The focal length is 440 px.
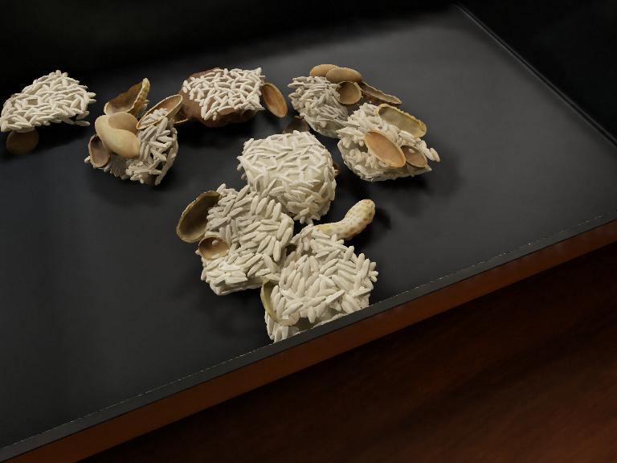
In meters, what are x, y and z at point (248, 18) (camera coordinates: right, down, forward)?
(-0.030, -0.107, 0.222)

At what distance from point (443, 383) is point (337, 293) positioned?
4.3 centimetres

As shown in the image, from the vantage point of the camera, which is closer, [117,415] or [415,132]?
[117,415]

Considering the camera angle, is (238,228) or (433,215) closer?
(238,228)

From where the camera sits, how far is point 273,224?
13.6 cm

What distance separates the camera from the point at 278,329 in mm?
127

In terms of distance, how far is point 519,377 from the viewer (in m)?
0.134

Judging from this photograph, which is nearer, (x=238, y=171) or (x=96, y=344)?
(x=96, y=344)

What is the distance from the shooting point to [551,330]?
14.3cm

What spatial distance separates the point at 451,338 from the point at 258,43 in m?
0.170

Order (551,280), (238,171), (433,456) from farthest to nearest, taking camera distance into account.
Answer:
(238,171) → (551,280) → (433,456)

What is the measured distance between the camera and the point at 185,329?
0.137 meters

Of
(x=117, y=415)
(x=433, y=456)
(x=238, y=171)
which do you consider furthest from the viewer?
(x=238, y=171)

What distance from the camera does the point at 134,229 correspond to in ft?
0.519

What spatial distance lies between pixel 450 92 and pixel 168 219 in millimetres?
139

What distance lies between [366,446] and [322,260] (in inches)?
2.10

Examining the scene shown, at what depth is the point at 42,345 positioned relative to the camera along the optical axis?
0.438ft

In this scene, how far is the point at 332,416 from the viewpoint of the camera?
0.126m

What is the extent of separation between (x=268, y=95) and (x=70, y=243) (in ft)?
0.327

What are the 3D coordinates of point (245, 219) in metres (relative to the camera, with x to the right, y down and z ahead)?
(-0.019, -0.004, 0.137)

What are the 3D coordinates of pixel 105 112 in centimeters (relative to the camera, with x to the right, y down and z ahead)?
(-7.9, -4.6, 17.2)

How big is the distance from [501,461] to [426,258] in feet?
0.209

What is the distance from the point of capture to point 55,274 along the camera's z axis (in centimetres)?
14.7
